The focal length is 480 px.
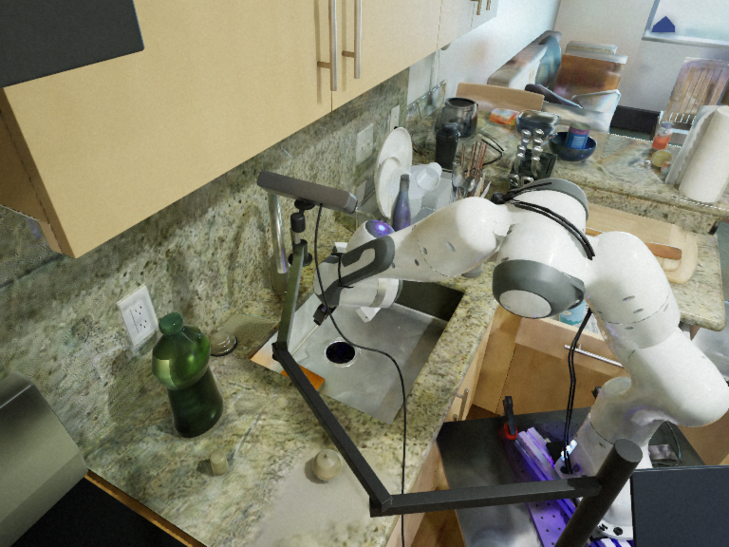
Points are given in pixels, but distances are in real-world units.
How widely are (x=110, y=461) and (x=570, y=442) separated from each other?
93.7 cm

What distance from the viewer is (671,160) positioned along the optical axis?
1.775m

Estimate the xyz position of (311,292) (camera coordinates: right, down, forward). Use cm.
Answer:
(-15.2, 5.6, 139.6)

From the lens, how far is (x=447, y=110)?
1.971m

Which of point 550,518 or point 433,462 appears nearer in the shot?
point 550,518

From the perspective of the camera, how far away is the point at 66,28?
0.248 m

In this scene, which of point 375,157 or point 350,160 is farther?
point 375,157

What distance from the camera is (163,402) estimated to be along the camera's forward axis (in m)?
1.066

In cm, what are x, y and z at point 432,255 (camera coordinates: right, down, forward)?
(10.4, -2.7, 74.0)

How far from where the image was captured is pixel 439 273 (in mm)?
762

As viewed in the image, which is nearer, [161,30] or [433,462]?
[161,30]

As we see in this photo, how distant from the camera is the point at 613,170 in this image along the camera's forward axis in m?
1.779

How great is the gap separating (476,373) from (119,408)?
120.9 cm

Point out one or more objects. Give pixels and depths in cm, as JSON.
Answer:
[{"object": "sink stopper", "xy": [223, 347], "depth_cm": 118.2}, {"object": "dark green bottle", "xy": [171, 369], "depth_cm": 86.8}, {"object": "wall cupboard door", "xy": [451, 23], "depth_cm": 126.0}]

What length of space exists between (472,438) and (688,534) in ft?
1.821

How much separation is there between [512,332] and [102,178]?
1.466 meters

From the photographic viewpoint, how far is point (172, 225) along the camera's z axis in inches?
39.39

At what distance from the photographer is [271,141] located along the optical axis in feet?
2.403
